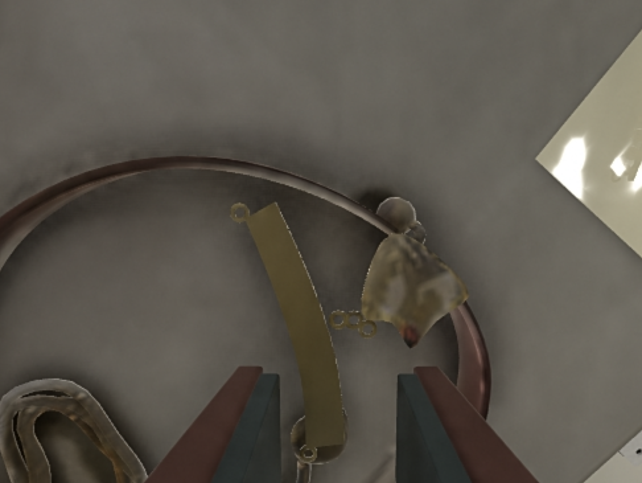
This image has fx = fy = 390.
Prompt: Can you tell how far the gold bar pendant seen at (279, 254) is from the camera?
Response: 0.06 meters

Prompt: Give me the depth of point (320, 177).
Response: 0.08 meters

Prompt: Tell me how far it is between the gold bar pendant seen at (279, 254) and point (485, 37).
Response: 0.06 meters

